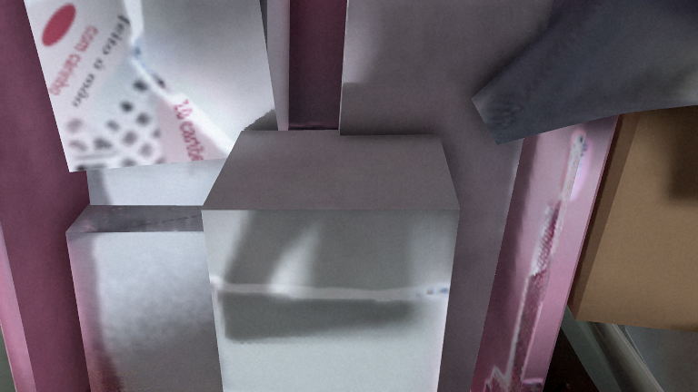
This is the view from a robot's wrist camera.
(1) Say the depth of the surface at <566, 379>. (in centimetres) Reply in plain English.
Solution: The camera is 20.3 centimetres from the surface at <566, 379>.
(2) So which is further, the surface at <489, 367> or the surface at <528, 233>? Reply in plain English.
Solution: The surface at <489, 367> is more distant.
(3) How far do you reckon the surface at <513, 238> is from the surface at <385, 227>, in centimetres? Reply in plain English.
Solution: Looks like 7.9 centimetres.
